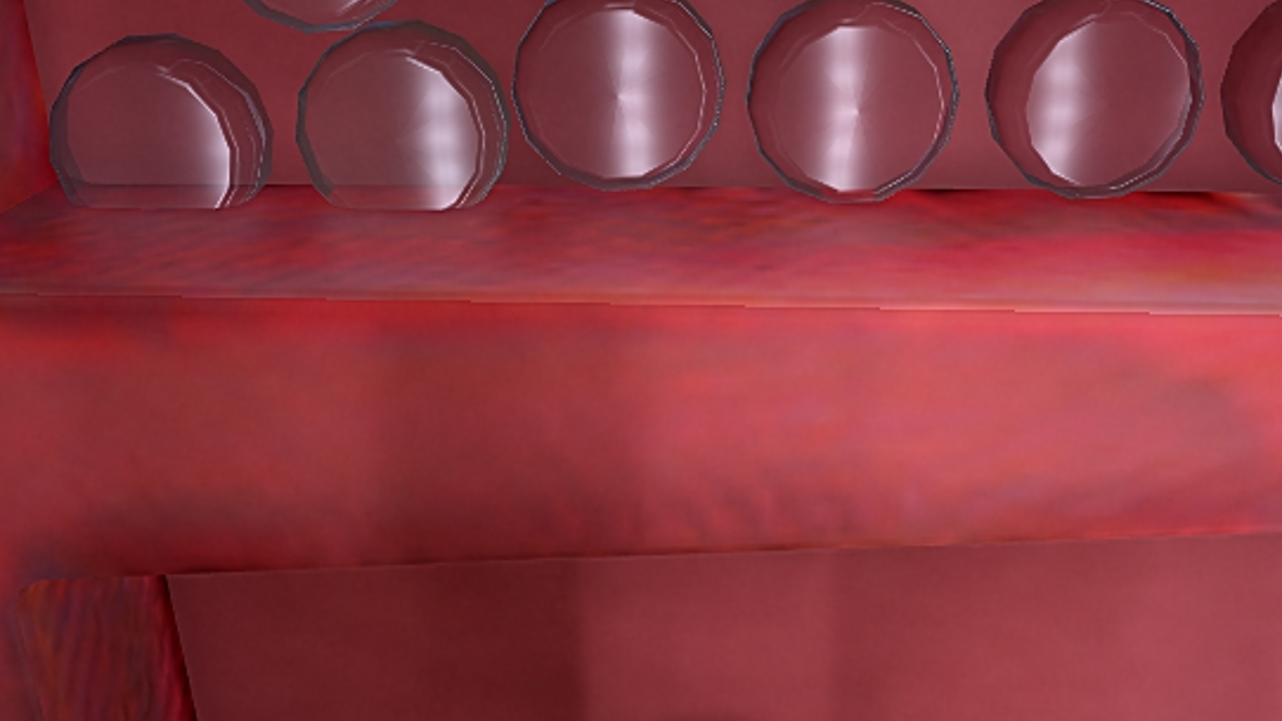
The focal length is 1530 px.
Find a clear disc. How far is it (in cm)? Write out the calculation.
Location: (183, 121)
Endpoints: (50, 120), (269, 120)
Size in the image = 269 - 50 = 219 px
Physical size: about 1.4 cm
Depth = focal length * physical size / size in the image = 1530 * 1.4 / 219 = 9.8 cm
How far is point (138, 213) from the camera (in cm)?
10.1
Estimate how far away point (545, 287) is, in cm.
9.0
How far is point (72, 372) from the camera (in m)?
0.090
